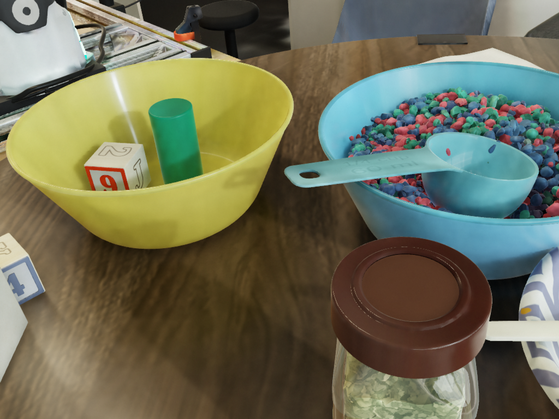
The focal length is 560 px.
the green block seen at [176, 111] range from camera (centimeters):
35.0
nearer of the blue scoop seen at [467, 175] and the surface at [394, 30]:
blue scoop seen at [467, 175]
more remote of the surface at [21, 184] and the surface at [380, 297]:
surface at [21, 184]
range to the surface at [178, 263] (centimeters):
33.2
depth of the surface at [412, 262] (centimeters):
16.4
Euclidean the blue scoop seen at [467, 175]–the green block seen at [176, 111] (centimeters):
18.0
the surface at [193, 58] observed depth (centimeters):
41.5
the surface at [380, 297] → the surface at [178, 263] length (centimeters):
19.9
